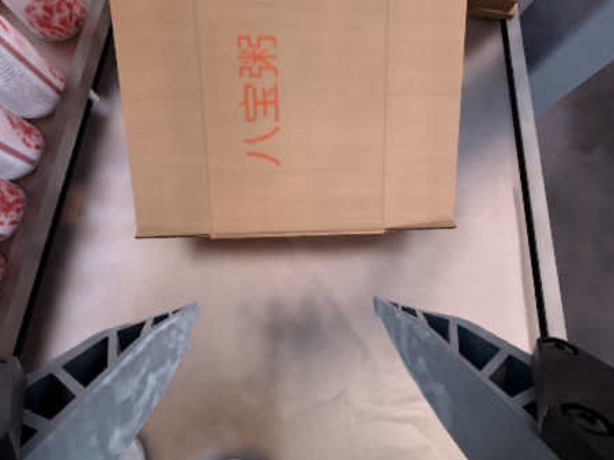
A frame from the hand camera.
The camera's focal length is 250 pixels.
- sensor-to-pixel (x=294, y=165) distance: 20.2 centimetres
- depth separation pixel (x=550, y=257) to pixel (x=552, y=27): 11.3 centimetres
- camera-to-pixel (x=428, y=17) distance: 20.2 centimetres
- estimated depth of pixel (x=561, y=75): 41.7 centimetres
